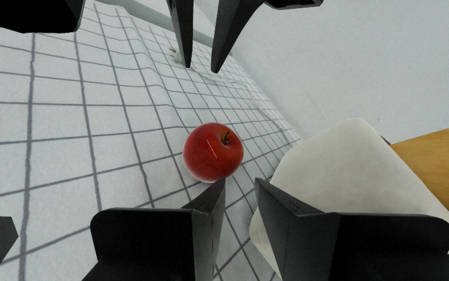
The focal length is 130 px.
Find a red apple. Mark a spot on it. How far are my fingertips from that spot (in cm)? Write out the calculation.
Where the fingertips would meet: pixel (240, 184), depth ≈ 10.8 cm
Red apple: pixel (207, 140), depth ≈ 14.0 cm
Ahead = object depth - fingertip depth = 14.0 - 10.8 = 3.2 cm
Right of the fingertips ≈ -3.1 cm
Down from the fingertips ≈ -3.6 cm
Distance = √(ahead² + right² + down²) = √(3.2² + (-3.1)² + (-3.6)²) = 5.7 cm
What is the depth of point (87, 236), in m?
0.11
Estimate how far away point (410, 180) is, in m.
0.08
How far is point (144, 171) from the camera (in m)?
0.16
